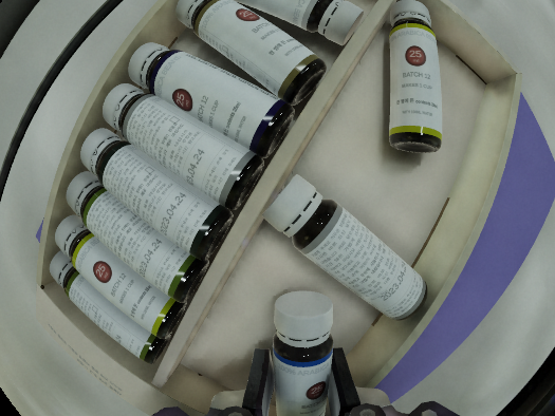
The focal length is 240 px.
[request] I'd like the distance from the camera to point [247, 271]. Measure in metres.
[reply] ~0.109 m
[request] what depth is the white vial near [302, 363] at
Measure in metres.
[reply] ~0.074 m
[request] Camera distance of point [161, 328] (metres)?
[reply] ~0.088 m
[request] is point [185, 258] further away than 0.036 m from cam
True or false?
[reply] true
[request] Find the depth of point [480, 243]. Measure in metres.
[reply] ~0.106 m
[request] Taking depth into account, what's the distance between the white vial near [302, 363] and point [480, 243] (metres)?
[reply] ~0.120 m
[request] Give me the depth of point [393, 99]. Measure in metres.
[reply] ~0.087 m
